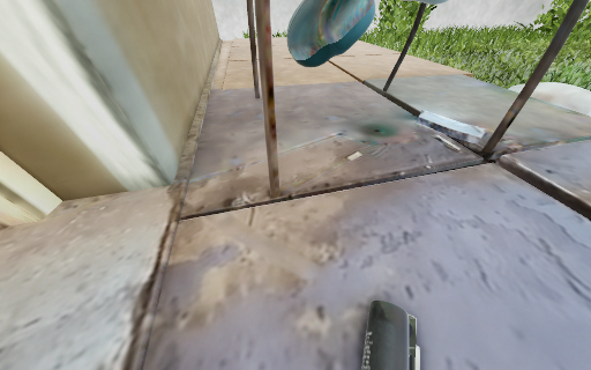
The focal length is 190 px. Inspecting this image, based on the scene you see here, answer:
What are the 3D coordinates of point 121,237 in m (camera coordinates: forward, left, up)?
(0.262, 0.236, -0.071)

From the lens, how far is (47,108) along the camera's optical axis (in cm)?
22.8

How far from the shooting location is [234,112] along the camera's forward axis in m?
0.586

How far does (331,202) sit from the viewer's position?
317mm

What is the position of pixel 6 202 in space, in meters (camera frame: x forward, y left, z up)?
(0.253, 0.379, -0.023)

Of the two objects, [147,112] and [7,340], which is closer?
[7,340]

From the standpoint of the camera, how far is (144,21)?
34.7 cm

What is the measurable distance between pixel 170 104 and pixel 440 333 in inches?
21.45

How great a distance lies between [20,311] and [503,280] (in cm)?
53.1

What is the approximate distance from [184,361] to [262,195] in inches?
8.42

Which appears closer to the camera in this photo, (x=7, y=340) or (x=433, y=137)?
(x=7, y=340)

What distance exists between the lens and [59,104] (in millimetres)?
229

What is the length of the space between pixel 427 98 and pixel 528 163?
1.247 ft

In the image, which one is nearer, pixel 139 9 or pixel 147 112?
pixel 147 112

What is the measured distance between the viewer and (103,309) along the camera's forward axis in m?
0.200

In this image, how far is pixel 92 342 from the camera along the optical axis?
0.180 metres

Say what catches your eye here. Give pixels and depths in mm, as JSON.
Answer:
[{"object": "dark grey cylinder", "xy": [389, 341], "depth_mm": 159}]

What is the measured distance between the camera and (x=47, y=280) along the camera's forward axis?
0.724ft
